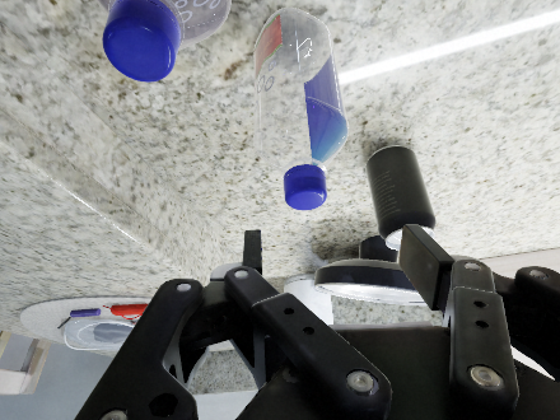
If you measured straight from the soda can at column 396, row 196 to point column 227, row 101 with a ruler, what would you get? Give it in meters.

0.219 m.

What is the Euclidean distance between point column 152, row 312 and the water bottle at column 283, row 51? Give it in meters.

0.233 m.

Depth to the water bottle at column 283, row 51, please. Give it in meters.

0.274 m.

